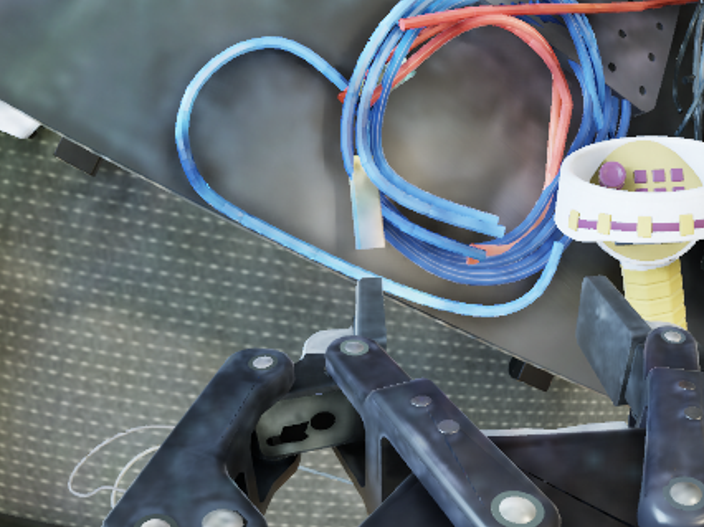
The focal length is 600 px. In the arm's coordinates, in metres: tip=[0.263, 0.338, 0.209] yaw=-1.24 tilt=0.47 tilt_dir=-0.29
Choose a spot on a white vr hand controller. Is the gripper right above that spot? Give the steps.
White vr hand controller: at (623, 180)
Where the gripper would land: (372, 284)
Error right in the image ≈ 0.121 m
Error up in the image ≈ 0.050 m
Image right, in the arm's axes = (cos(yaw), sin(yaw)) = (cos(-1.24), sin(-1.24)) = (0.325, -0.946)
Image up, in the arm's axes = (-sin(yaw), cos(yaw)) = (0.946, 0.325)
Move = error right × image right + error up × image up = 0.121 × (0.325, -0.946) + 0.050 × (0.946, 0.325) = (0.087, -0.098) m
New position = tip + move = (0.263, 0.338) + (0.087, -0.098) = (0.350, 0.240) m
Length of the move = √(0.087² + (-0.098)²) = 0.131 m
Lined up (within 0.02 m)? 0.131 ≥ 0.02, so no
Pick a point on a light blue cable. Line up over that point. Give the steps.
Light blue cable: at (319, 61)
Where the gripper would land: (372, 284)
Error right in the image ≈ -0.027 m
Error up in the image ≈ 0.103 m
Image right, in the arm's axes = (cos(yaw), sin(yaw)) = (cos(-1.24), sin(-1.24)) = (0.325, -0.946)
Image up, in the arm's axes = (-sin(yaw), cos(yaw)) = (0.946, 0.325)
Move = error right × image right + error up × image up = -0.027 × (0.325, -0.946) + 0.103 × (0.946, 0.325) = (0.089, 0.059) m
New position = tip + move = (0.263, 0.338) + (0.089, 0.059) = (0.352, 0.397) m
Length of the move = √(0.089² + 0.059²) = 0.107 m
Already lined up (within 0.02 m)? 0.107 ≥ 0.02, so no
